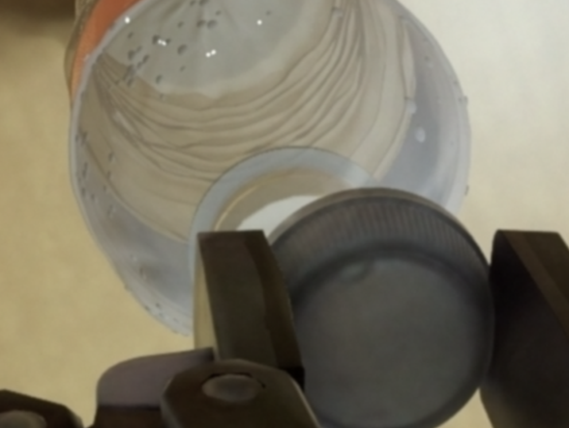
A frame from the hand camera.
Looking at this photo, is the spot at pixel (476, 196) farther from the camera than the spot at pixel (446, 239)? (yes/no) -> Yes
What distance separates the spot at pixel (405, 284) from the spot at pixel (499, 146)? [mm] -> 253 mm
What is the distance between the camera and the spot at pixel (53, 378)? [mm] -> 425 mm
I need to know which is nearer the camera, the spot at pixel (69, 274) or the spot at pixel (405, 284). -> The spot at pixel (405, 284)
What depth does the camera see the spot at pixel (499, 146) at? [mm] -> 416 mm
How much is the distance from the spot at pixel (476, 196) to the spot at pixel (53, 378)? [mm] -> 129 mm
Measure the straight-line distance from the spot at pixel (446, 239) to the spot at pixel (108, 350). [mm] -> 265 mm
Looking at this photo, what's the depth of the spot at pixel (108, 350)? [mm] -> 424 mm
